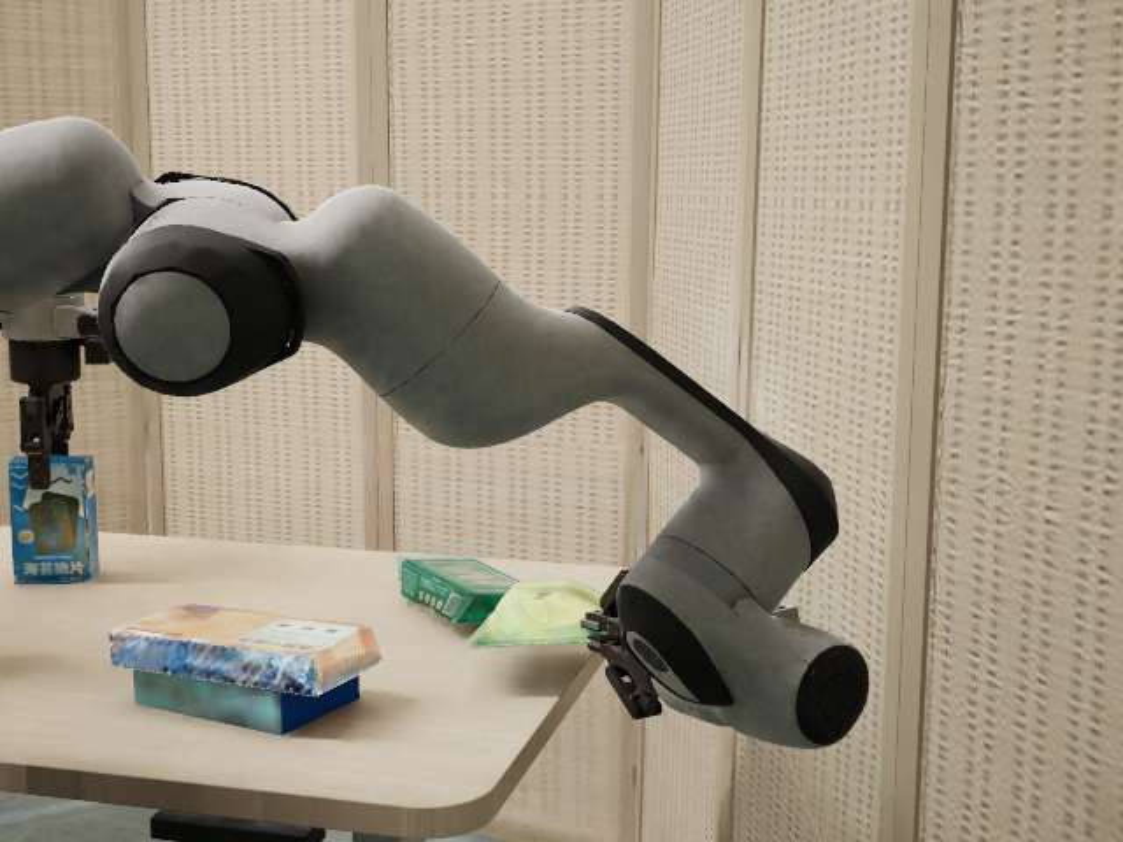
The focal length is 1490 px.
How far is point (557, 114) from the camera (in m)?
2.367
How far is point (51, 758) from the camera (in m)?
1.155
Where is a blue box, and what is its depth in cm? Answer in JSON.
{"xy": [53, 549], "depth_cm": 164.9}
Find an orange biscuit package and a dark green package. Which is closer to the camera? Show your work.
Orange biscuit package: at (218, 656), depth ≈ 122.3 cm
Dark green package: at (450, 592), depth ≈ 149.9 cm
Compare the depths: 122.3 < 149.9
Closer: orange biscuit package
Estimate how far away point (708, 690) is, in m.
1.008
